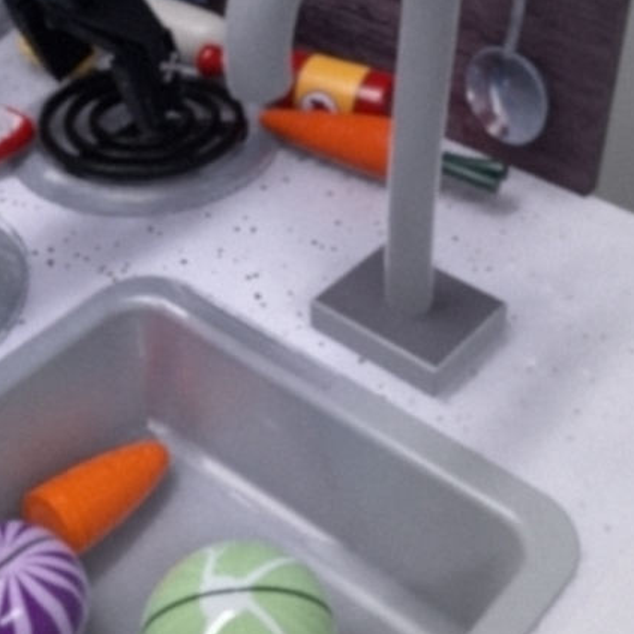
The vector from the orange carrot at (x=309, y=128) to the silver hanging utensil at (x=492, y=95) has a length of 90 millimetres.
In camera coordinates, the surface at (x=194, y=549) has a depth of 491 millimetres.
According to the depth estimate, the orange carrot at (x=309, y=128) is 559 millimetres from the camera.
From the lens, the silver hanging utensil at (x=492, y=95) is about 544 millimetres away.
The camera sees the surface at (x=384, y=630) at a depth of 463 millimetres.
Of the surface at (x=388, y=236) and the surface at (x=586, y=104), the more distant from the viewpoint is the surface at (x=586, y=104).
